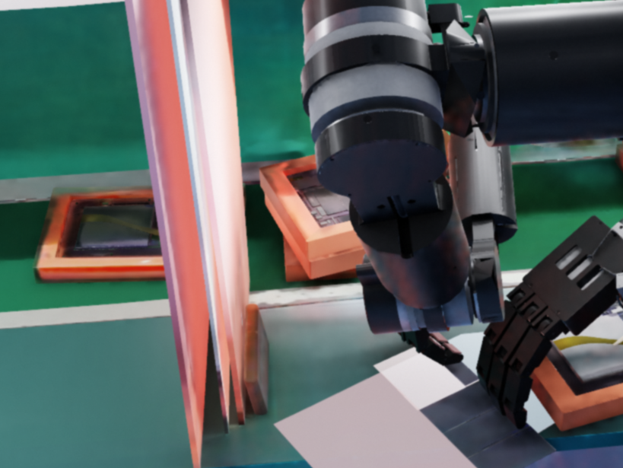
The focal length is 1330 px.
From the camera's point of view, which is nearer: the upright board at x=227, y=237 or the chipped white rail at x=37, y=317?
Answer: the upright board
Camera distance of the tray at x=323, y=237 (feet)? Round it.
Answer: 7 ft
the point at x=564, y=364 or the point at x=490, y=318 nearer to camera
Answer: the point at x=490, y=318
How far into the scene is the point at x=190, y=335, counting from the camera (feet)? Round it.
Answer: 6 ft
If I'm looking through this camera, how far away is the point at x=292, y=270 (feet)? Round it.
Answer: 7 ft
